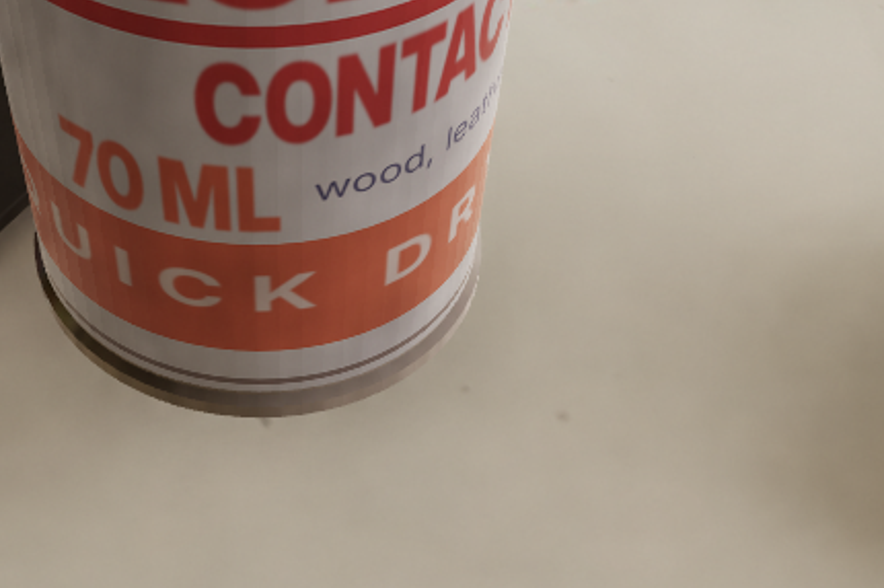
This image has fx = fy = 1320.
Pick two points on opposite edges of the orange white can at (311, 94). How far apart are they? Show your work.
True span ≈ 6.0 cm
Opposite edges: (10, 105), (499, 88)
Apparent span = √((499 − 10)² + (105 − 88)²) = 489 px
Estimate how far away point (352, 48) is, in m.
0.140
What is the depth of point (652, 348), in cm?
23.6
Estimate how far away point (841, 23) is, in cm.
30.3
